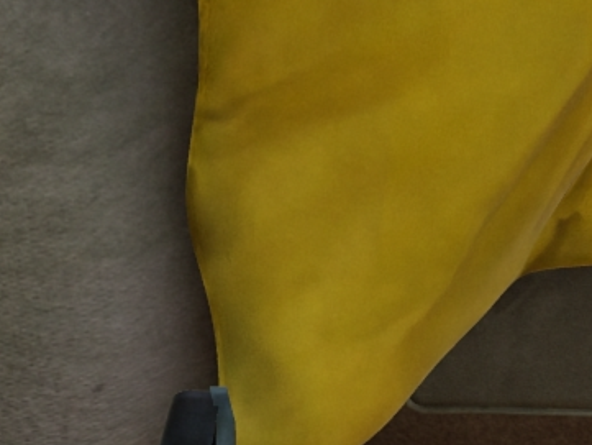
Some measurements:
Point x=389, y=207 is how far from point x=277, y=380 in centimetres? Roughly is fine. approximately 9 centimetres
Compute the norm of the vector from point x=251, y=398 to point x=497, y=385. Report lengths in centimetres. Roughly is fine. approximately 31 centimetres
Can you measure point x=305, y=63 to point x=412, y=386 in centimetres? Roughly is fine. approximately 21 centimetres
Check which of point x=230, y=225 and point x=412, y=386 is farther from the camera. point x=412, y=386
